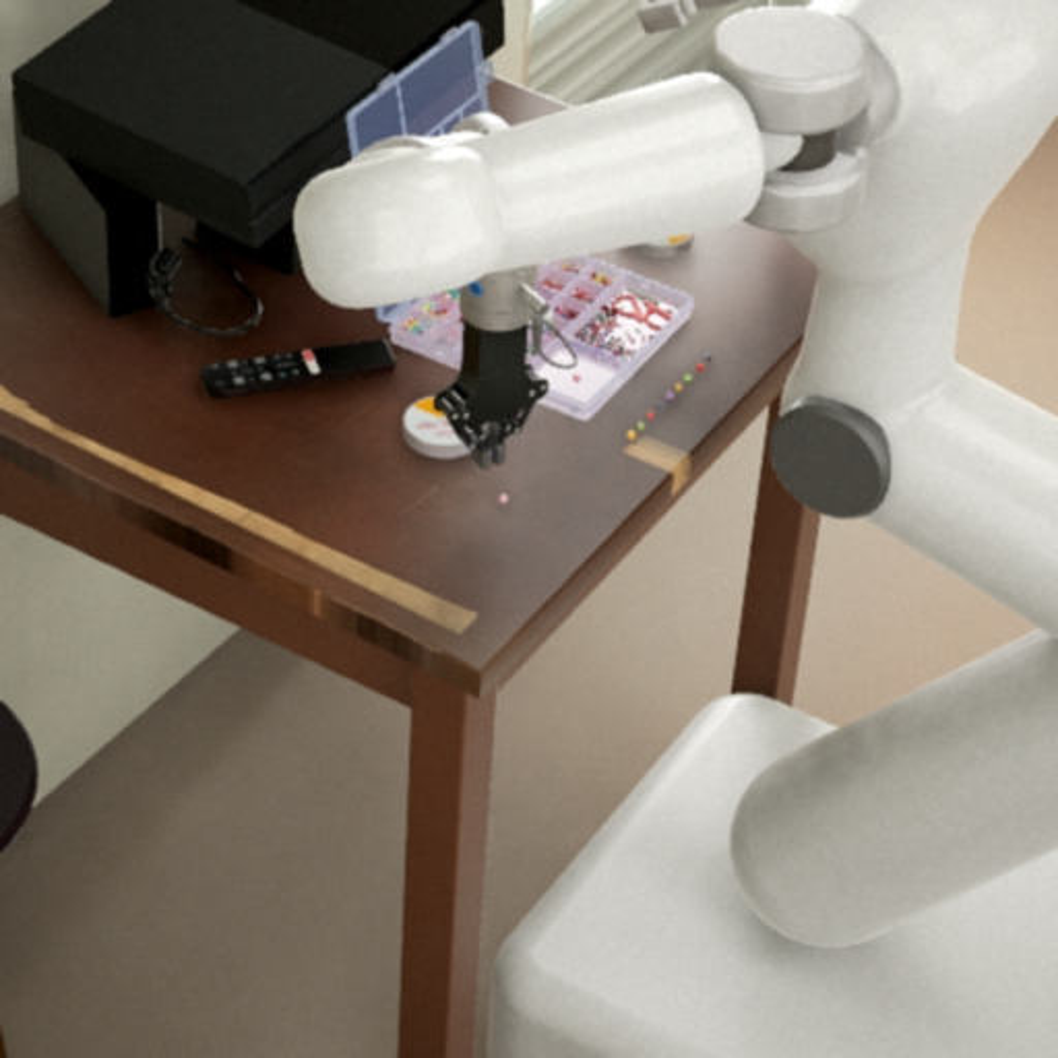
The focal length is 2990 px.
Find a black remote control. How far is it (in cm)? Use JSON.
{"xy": [296, 377], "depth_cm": 245.5}
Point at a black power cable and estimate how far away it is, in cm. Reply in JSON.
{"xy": [158, 282], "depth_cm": 248.6}
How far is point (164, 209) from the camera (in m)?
2.655
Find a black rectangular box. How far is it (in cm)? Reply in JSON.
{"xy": [50, 189], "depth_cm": 256.3}
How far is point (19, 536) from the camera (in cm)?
292.0
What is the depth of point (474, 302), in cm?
222.7
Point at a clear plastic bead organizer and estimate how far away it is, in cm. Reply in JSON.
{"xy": [610, 372], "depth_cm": 250.3}
